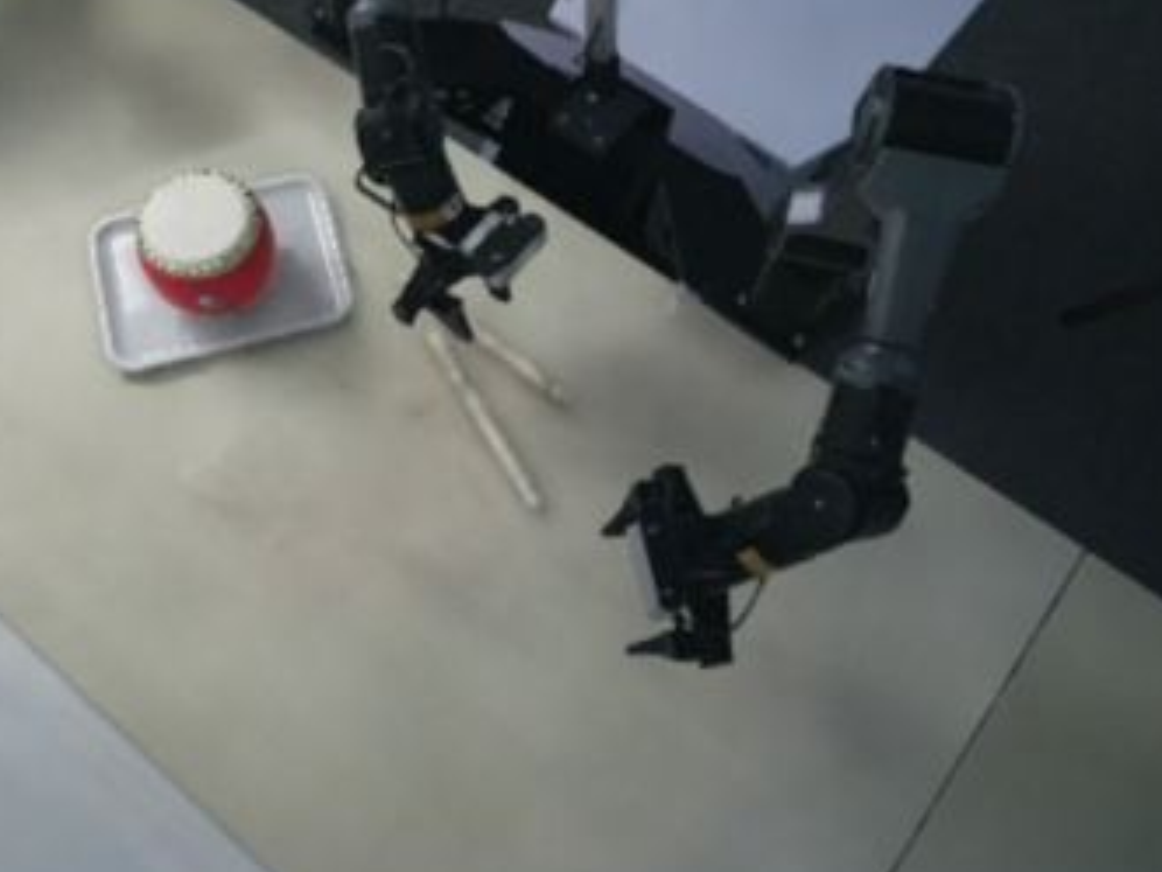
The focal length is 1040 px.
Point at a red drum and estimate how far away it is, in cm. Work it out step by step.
Position in the image: (222, 271)
Opposite edges: (206, 171), (206, 317)
Size in the image = 317 − 171 = 146 px
True size ≈ 14.6 cm
Distance from the camera = focal length × true size ÷ size in the image = 1040 × 14.6 ÷ 146 = 104.0 cm
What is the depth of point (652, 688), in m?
0.958
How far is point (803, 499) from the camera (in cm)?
71.9
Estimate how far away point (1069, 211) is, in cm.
207.6
